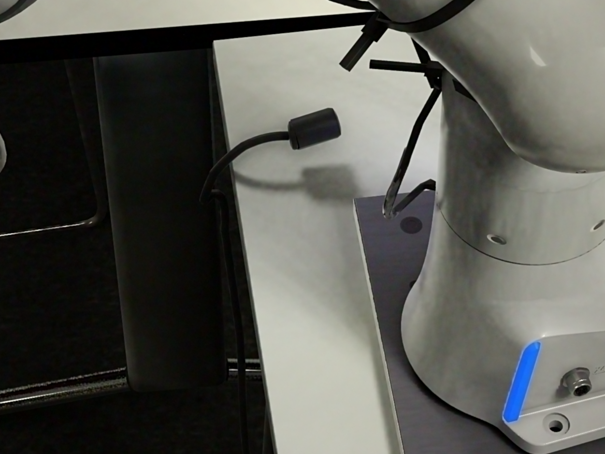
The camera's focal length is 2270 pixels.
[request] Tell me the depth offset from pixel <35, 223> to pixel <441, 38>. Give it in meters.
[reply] about -1.37 m
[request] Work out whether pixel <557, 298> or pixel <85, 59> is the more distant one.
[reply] pixel <85, 59>
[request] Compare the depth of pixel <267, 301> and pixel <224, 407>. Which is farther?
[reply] pixel <224, 407>
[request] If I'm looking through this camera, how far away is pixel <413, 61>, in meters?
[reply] about 1.62 m
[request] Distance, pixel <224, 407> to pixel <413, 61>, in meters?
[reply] about 0.79 m
